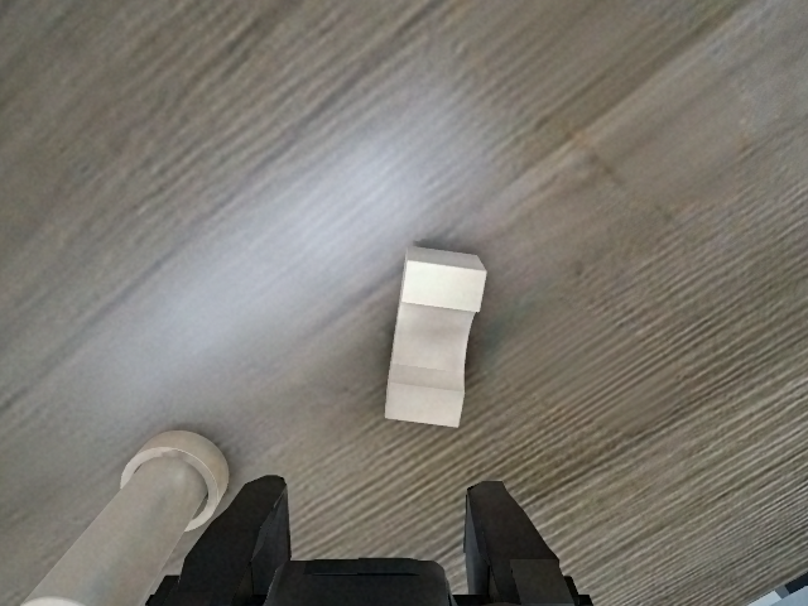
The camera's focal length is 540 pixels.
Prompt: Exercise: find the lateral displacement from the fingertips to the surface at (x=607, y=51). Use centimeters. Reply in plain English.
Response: Centering the tool tip on the surface at (x=607, y=51) calls for a sideways translation of 8.2 centimeters right.

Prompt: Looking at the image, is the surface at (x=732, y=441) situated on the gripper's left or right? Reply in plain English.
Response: The surface at (x=732, y=441) is positioned to the gripper's right.

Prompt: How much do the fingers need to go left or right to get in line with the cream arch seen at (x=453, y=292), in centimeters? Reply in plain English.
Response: Lining my fingers up with the cream arch seen at (x=453, y=292) takes a sideways move of 2.5 centimeters right.

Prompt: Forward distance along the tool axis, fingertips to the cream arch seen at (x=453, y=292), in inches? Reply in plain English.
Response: Along the gripper's pointing direction, the cream arch seen at (x=453, y=292) lies ahead of the fingertips by 1.8 inches.

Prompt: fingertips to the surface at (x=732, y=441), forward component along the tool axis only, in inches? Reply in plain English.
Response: Measured along the approach axis, the fingertips are short of the surface at (x=732, y=441) by 2.9 inches.

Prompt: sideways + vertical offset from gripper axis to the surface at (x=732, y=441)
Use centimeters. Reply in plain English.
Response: Aligning the claw with the surface at (x=732, y=441) in the end effector's frame takes 15.2 centimeters right and 1.7 centimeters down.

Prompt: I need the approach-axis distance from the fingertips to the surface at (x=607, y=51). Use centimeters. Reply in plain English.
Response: Along the tool axis, the surface at (x=607, y=51) sits beyond the tool tip by 7.3 centimeters.

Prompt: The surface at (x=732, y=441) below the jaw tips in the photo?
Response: No.

